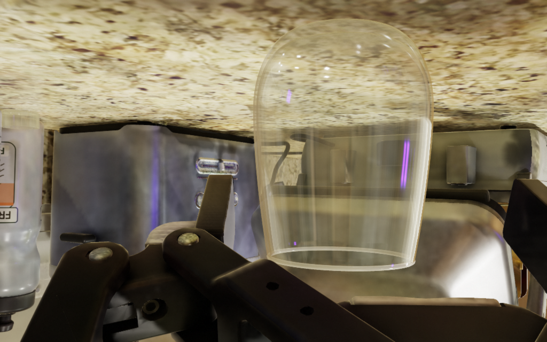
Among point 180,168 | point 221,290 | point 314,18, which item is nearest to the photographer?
point 221,290

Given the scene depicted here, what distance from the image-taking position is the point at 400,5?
0.202 metres

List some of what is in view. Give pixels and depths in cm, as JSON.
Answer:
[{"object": "clear drinking glass", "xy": [349, 177], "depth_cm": 19.9}]

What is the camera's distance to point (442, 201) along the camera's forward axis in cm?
46.9

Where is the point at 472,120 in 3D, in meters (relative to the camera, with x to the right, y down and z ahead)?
(0.211, -0.054, 0.537)

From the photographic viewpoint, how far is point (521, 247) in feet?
0.500

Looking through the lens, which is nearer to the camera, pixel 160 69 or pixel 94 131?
pixel 160 69

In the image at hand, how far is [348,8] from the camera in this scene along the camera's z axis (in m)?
0.207

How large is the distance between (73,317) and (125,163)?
1.612 feet

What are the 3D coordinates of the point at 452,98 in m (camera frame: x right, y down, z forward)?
(0.144, -0.059, 0.406)

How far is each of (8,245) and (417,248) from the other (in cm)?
43.1

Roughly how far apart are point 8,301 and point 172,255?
0.528m

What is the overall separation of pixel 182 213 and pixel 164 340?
1.334 feet

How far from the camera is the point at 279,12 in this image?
21.3 centimetres

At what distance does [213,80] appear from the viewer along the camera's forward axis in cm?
35.4

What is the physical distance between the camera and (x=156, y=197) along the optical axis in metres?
0.569

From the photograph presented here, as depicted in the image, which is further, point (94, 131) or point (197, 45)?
point (94, 131)

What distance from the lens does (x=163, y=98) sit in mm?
430
